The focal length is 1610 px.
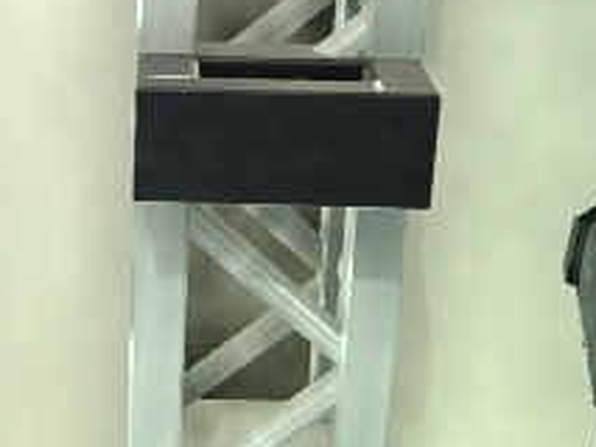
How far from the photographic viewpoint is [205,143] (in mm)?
117

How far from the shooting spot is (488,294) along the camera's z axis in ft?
0.519

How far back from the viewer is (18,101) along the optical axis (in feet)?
0.483

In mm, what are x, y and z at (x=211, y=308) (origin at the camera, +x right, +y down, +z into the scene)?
(-8, 8, 157)

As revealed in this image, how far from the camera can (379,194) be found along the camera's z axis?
0.119 m

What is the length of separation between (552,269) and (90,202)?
0.045m

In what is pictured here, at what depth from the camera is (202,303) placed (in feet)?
0.513

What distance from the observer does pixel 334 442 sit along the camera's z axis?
0.452 feet

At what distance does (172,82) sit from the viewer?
0.116m

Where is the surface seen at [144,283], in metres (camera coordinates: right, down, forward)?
(-0.013, 0.005, 0.131)

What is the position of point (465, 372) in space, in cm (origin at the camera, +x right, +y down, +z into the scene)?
(1.6, 1.5, 16.1)

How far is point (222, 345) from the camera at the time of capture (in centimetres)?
15.8

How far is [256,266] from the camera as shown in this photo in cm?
13.1
